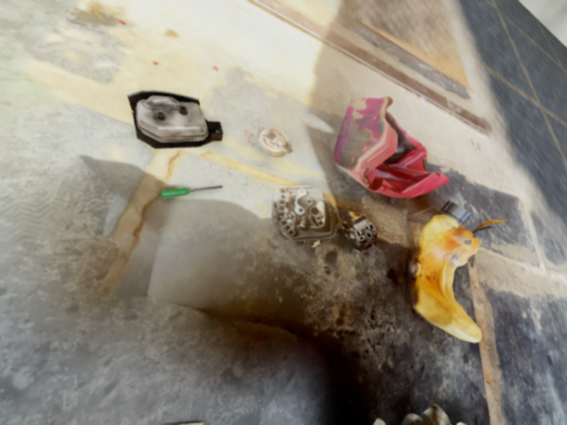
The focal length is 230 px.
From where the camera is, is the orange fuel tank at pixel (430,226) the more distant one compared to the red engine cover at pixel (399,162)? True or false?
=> False
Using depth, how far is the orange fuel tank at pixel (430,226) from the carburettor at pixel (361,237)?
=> approx 5.9 inches
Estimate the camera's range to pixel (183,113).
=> Somewhere near 14.7 inches.
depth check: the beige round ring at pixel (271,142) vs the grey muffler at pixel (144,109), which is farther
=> Farther: the beige round ring
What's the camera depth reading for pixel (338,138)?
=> Roughly 20.3 inches.
